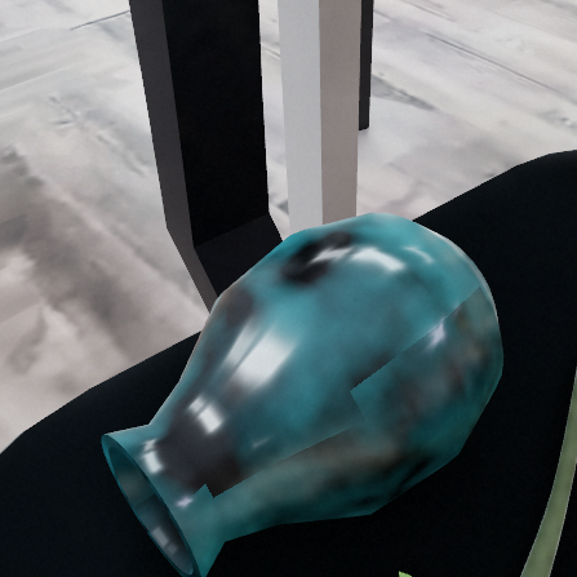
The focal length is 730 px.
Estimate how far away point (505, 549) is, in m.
0.248
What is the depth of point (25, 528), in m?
0.247
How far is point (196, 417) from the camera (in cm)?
20.3
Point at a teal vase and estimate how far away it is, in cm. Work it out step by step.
Pixel: (396, 351)
Edges: (131, 507), (481, 273)
Size in pixels = √((481 − 131)² + (507 − 273)²) = 421 px
True size ≈ 13.1 cm
Depth = focal length × true size / size in pixels = 730 × 13.1 / 421 = 22.7 cm
